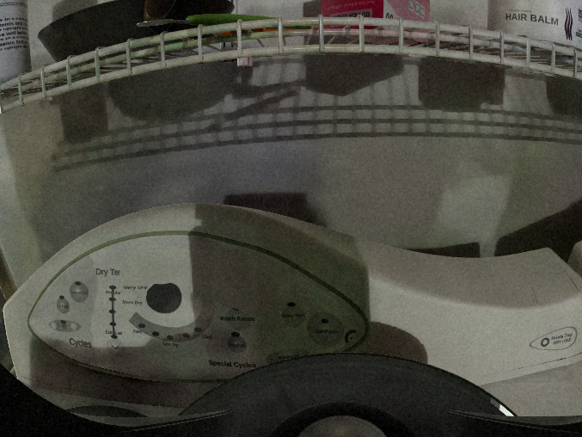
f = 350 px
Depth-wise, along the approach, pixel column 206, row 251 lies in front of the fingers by 185 mm.
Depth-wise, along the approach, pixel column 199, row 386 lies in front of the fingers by 141 mm.
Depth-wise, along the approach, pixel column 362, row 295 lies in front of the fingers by 178 mm.
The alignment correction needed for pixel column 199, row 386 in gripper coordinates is 127 mm to the left and 123 mm down.
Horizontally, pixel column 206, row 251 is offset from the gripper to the left.
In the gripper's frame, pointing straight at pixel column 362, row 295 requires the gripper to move down.
